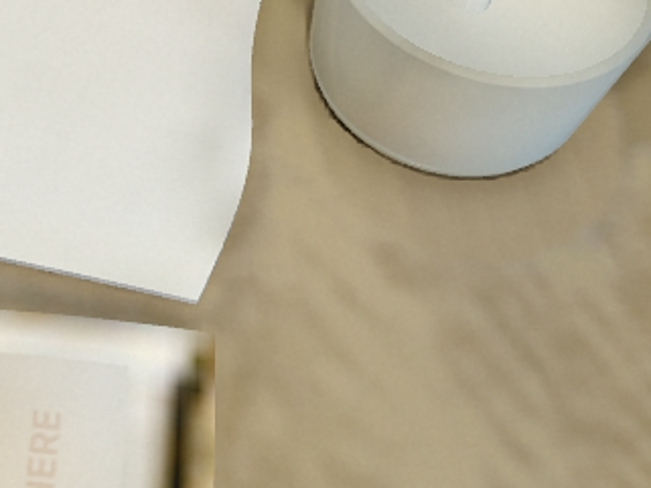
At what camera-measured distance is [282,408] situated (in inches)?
8.03

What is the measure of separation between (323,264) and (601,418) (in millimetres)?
59

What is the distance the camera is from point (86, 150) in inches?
8.75

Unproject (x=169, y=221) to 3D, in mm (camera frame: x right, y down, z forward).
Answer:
(-30, -4, 216)

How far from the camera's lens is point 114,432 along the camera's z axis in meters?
0.19

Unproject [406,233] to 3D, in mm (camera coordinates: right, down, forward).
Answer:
(16, -2, 230)

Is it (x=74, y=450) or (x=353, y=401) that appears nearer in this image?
(x=74, y=450)

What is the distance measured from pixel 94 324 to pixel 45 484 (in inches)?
1.26

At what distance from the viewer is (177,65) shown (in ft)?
0.78

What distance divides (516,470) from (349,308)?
4.2 centimetres

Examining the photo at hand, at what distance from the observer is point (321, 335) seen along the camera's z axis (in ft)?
0.70

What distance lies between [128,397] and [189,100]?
6.9 centimetres

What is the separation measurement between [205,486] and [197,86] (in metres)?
0.09

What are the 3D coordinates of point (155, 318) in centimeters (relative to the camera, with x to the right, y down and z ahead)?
(-3.2, 1.4, 20.9)

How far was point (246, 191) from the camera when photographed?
228 millimetres

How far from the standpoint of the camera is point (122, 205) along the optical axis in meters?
0.22

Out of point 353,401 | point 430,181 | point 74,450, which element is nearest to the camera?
point 74,450

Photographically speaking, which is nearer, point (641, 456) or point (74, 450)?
point (74, 450)

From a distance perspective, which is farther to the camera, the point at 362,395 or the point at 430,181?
the point at 430,181

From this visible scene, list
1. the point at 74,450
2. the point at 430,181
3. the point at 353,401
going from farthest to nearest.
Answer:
the point at 430,181 > the point at 353,401 > the point at 74,450

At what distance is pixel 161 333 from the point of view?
0.20 meters

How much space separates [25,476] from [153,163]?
2.79 inches

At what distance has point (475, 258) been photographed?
23.0 centimetres
